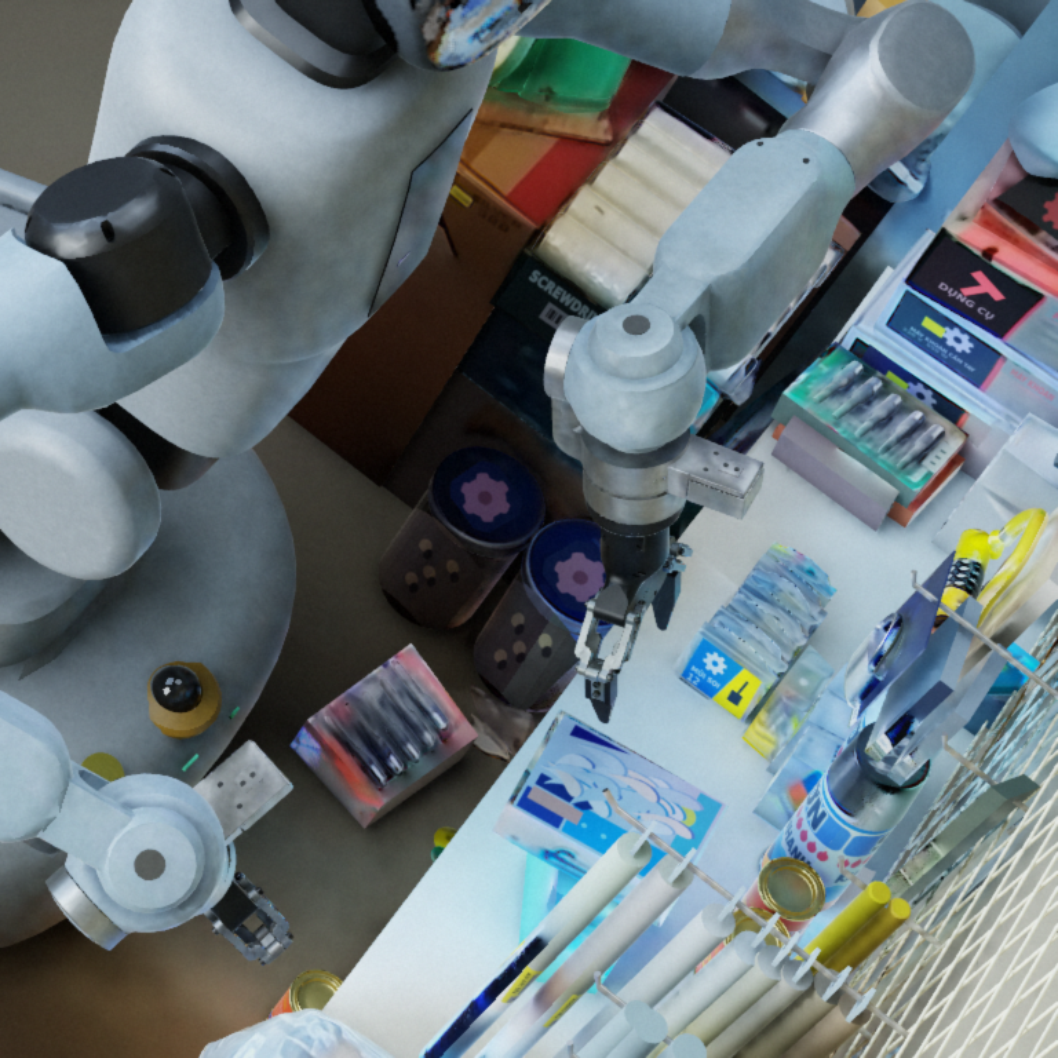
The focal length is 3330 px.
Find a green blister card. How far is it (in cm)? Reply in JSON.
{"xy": [835, 396], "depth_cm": 288.6}
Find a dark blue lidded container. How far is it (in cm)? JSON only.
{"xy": [436, 593], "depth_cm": 306.6}
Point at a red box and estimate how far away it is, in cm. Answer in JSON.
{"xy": [357, 740], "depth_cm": 297.1}
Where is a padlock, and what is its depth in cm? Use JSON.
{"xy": [889, 644], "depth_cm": 228.5}
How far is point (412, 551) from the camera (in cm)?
305.5
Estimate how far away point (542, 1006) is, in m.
2.192
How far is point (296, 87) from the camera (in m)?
2.061
